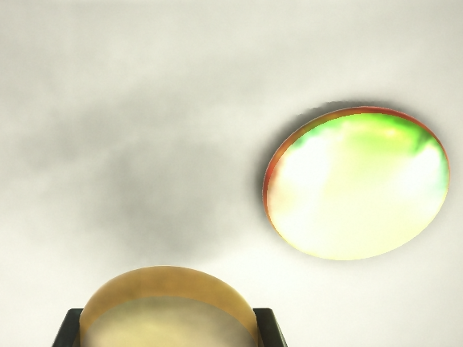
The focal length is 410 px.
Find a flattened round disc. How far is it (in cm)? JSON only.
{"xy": [394, 182], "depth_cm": 16.2}
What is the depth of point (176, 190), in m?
0.176
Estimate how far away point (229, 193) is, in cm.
17.6
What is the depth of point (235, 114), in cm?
16.0
